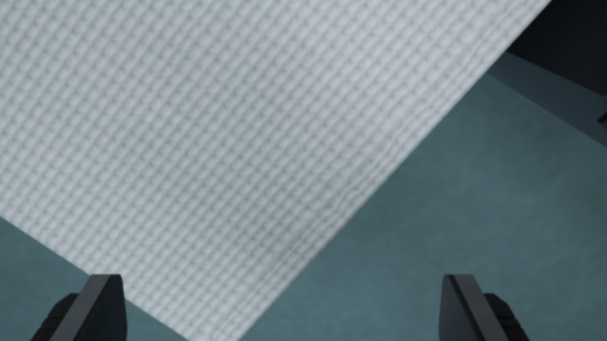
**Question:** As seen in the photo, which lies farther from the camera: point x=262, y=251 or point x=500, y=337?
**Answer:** point x=262, y=251

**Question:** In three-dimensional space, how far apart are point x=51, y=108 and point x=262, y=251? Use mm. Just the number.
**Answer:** 186

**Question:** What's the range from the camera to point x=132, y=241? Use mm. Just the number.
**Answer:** 465

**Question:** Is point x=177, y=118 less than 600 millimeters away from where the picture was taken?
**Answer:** yes

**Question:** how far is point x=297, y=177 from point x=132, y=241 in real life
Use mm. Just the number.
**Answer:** 136

